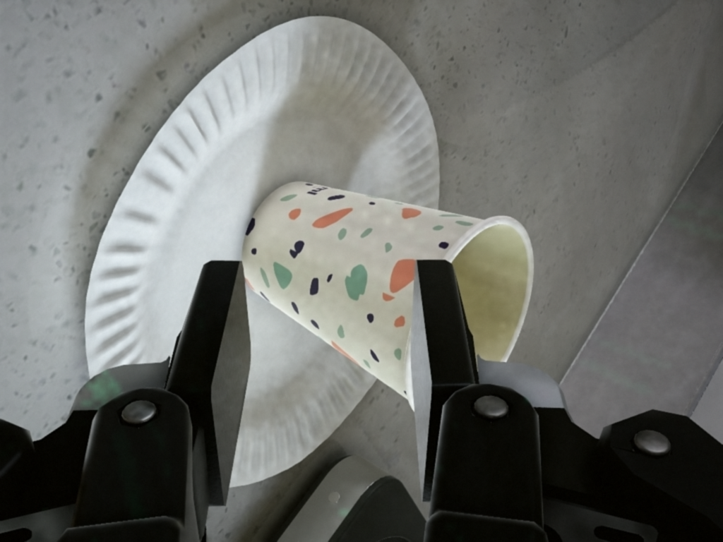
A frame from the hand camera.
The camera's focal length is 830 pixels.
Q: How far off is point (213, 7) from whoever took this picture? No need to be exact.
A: Estimated at 13 inches.
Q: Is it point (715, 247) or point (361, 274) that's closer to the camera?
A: point (361, 274)
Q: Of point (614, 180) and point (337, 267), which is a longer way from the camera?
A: I think point (614, 180).
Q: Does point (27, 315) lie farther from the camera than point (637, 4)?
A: no
